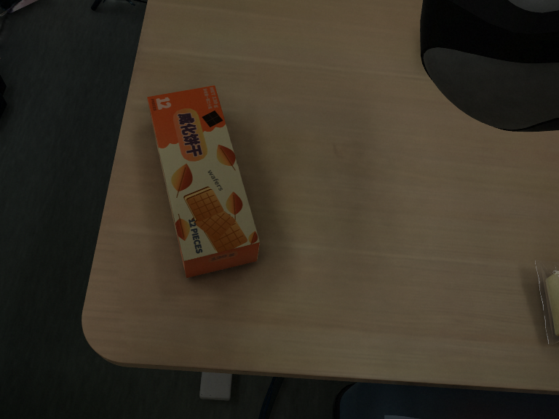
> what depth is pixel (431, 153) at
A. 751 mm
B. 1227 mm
A
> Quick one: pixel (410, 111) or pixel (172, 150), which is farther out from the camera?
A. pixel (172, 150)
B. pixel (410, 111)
B
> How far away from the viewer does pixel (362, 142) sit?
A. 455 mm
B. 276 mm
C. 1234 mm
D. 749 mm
D
